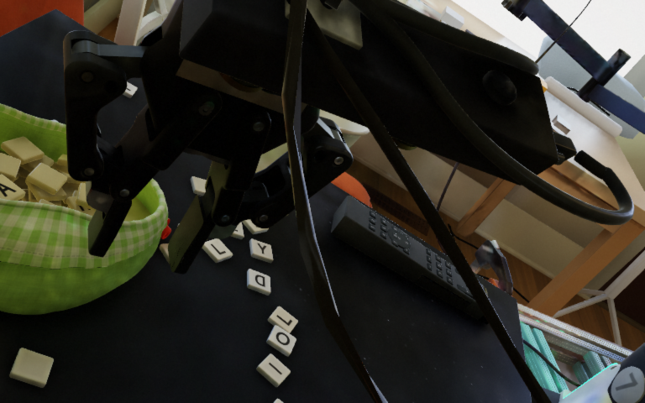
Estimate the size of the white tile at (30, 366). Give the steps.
Actual span: about 1.9 cm
Opposite edges: (14, 361), (49, 373)
Span in the image = sqrt((49 - 14)^2 + (373 - 361)^2) = 37 px
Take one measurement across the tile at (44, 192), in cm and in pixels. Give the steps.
Actual span: about 2.1 cm
Opposite edges: (30, 189), (65, 198)
Span in the image = sqrt((65 - 30)^2 + (198 - 189)^2) = 36 px
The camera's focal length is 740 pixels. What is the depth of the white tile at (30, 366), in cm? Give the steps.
Depth = focal length * actual span / span in the image = 740 * 1.9 / 37 = 38.0 cm
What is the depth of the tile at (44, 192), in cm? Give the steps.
Depth = focal length * actual span / span in the image = 740 * 2.1 / 36 = 43.2 cm
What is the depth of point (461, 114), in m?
0.221
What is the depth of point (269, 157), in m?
0.603
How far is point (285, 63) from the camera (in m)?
0.182
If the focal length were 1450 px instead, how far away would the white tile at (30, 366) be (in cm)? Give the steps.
Depth = focal length * actual span / span in the image = 1450 * 1.9 / 37 = 74.5 cm
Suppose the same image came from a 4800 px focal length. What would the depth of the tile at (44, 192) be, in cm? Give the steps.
Depth = focal length * actual span / span in the image = 4800 * 2.1 / 36 = 280.0 cm
